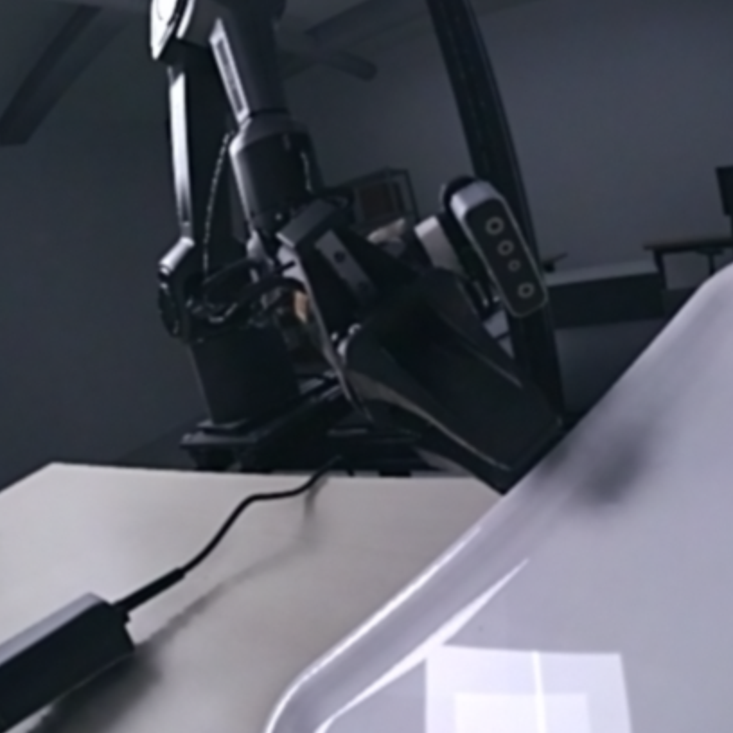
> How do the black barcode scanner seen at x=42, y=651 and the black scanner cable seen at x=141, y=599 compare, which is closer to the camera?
black barcode scanner
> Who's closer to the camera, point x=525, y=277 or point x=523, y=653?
point x=523, y=653
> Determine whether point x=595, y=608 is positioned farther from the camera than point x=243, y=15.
no
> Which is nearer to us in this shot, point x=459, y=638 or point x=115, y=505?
point x=459, y=638
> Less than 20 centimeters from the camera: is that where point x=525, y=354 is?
no
